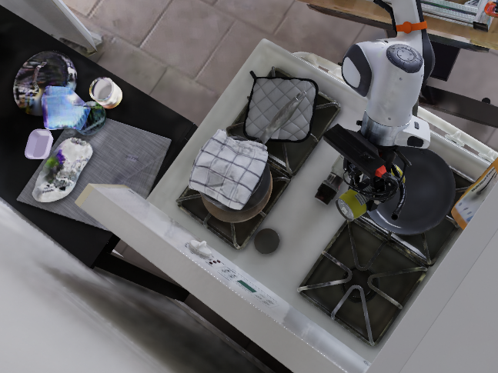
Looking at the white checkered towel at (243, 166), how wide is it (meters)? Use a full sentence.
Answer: In reality, the white checkered towel at (243, 166) is 0.15 meters wide.
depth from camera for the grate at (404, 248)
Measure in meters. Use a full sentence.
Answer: The grate at (404, 248) lies at roughly 1.80 meters from the camera.
